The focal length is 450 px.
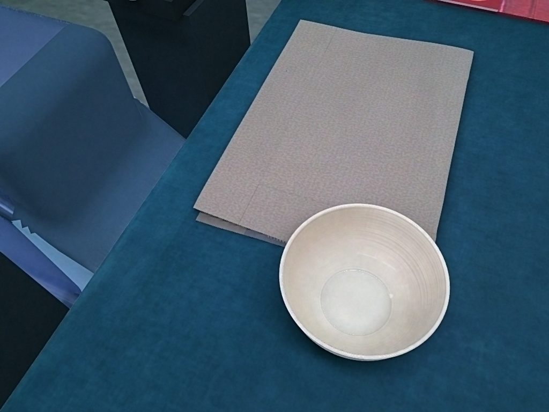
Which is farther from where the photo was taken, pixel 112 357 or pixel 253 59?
pixel 253 59

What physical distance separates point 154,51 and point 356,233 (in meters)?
0.475

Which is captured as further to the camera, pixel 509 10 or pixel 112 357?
pixel 509 10

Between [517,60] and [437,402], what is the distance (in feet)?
1.277

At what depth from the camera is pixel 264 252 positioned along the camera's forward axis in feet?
1.296

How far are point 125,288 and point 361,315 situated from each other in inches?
7.76

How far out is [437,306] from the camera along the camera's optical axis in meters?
0.311

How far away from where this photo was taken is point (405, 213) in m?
0.401

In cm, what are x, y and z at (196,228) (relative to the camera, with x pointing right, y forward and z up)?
(-7.1, 41.3, -2.0)

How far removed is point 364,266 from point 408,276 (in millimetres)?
37

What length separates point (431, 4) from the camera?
0.574 metres

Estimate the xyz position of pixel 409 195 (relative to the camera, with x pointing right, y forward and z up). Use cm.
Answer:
(12.2, 41.1, 1.0)

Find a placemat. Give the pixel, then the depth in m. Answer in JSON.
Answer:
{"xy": [328, 83], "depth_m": 0.502}

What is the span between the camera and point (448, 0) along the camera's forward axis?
56.6 centimetres

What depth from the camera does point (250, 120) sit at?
47.5cm

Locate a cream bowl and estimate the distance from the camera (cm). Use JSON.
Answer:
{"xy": [388, 276], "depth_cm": 36.6}

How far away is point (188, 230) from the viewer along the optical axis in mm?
411

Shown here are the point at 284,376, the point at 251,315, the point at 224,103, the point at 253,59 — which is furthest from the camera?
the point at 253,59

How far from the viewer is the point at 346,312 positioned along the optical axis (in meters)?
0.357
